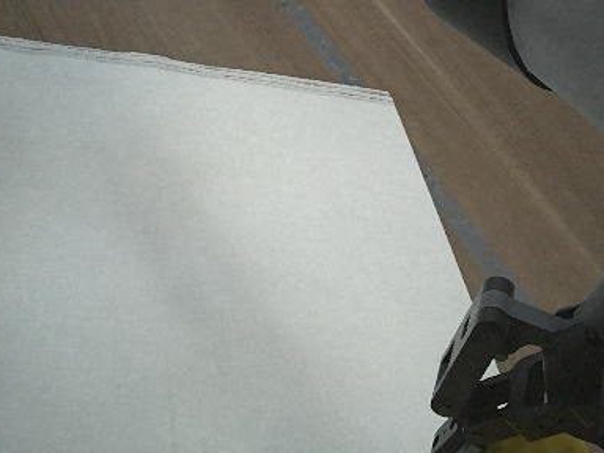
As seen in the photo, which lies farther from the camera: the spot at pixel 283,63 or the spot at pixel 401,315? the spot at pixel 283,63
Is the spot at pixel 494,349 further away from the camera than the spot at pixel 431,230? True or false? false
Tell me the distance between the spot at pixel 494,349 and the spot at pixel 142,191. about 12.0 in
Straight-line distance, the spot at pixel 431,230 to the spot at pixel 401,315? about 3.5 in
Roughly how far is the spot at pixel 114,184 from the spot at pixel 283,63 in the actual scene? about 8.2 in
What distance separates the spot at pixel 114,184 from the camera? about 22.2 in
